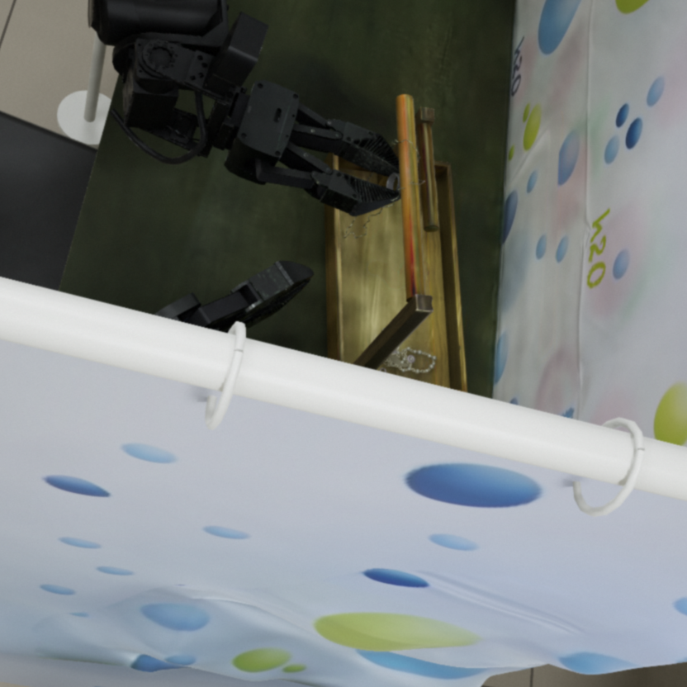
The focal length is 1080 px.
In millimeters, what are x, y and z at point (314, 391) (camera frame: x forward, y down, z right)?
(363, 16, -10)

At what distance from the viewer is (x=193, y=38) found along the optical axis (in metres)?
1.007

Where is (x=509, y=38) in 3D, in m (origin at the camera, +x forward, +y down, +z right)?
(1.460, -0.415, 0.226)

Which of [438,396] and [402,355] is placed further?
[402,355]

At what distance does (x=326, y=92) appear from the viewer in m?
1.339

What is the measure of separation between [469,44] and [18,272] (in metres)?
0.728

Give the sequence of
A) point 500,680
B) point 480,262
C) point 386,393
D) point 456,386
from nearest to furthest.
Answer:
point 386,393 → point 456,386 → point 480,262 → point 500,680

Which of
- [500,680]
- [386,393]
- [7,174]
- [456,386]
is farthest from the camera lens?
[500,680]

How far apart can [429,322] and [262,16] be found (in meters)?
0.447

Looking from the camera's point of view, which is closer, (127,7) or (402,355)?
(127,7)

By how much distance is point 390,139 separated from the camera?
1342 millimetres

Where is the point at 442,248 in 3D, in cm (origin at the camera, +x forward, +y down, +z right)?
(129.4, -11.4, 12.0)

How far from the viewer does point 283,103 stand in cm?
102.8

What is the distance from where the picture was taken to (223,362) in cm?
35.6

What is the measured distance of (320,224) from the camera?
126.9cm

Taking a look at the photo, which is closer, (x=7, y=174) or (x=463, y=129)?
(x=463, y=129)

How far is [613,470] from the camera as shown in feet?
1.274

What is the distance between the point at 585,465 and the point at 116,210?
90.1 cm

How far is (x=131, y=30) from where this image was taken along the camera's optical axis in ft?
3.344

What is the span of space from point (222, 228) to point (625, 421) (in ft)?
2.881

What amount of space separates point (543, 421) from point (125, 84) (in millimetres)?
757

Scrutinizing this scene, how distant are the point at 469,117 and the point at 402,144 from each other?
1.240 feet

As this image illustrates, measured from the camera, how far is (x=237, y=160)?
1027mm
